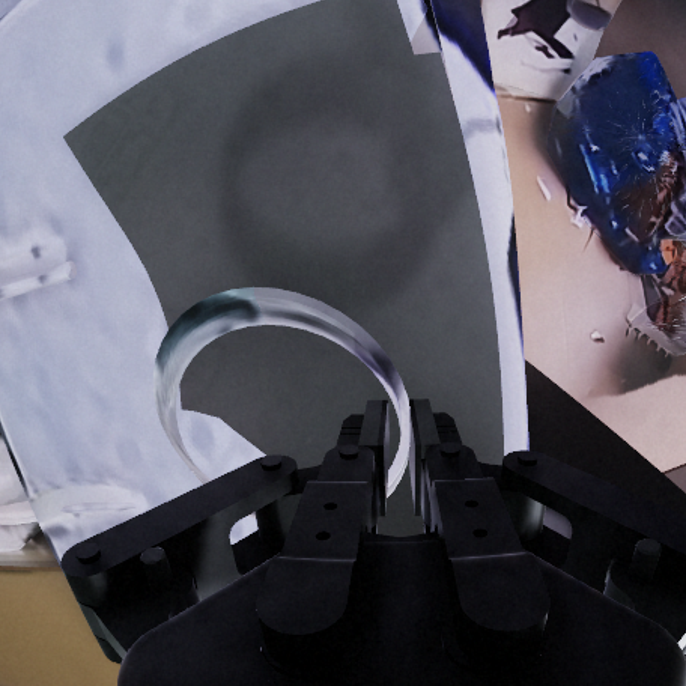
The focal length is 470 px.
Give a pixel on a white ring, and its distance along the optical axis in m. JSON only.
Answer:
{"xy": [270, 309], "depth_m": 0.143}

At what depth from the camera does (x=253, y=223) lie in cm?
18.8

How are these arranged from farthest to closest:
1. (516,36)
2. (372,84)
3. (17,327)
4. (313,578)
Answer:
(516,36) → (17,327) → (372,84) → (313,578)

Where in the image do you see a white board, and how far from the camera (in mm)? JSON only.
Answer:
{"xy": [515, 62], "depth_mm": 943}

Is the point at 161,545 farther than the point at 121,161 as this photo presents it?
No

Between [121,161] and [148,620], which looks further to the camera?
[121,161]

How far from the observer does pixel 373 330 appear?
7.72 inches

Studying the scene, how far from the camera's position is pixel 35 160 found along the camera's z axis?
0.617 ft

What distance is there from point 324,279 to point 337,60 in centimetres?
9.2

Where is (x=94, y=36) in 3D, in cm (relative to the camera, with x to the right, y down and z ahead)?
(-12.3, -14.7, 17.4)

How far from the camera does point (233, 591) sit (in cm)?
6.8

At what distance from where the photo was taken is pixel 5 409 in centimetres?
21.8

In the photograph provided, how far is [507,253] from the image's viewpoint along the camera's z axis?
8.23 inches

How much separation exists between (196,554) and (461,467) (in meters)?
0.06

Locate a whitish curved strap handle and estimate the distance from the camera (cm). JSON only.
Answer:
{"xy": [9, 288], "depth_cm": 19.4}

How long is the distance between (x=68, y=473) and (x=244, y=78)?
21.3 centimetres

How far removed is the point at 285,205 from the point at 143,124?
0.246 feet

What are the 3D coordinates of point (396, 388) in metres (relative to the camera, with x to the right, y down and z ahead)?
(0.016, 0.014, 0.141)

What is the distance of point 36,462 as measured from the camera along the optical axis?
22.3 cm

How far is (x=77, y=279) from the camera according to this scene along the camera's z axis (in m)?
0.20
